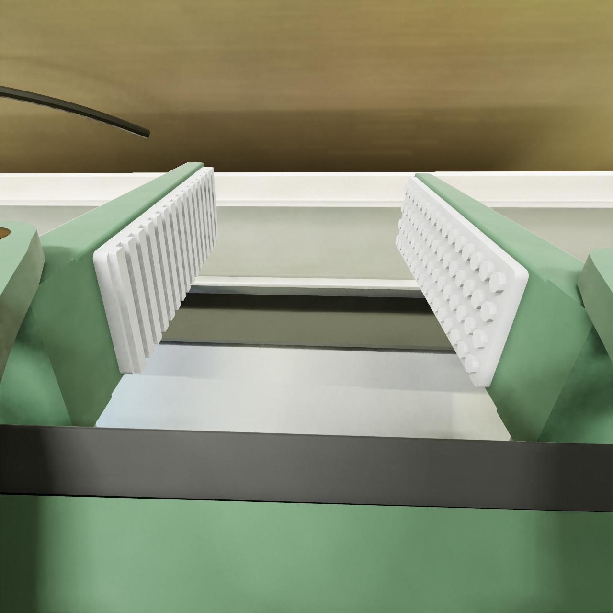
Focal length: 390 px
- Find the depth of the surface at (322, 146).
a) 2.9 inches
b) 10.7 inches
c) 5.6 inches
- b) 10.7 inches
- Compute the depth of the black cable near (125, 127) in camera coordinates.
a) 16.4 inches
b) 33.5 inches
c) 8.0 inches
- c) 8.0 inches
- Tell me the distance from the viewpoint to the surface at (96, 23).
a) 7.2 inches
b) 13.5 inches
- a) 7.2 inches
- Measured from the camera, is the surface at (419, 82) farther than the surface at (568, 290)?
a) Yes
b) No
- a) Yes
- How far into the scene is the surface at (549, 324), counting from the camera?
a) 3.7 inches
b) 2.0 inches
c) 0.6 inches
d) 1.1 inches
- b) 2.0 inches
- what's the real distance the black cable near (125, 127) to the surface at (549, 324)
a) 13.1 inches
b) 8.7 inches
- b) 8.7 inches
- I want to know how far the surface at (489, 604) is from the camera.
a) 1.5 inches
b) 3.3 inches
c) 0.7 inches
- c) 0.7 inches
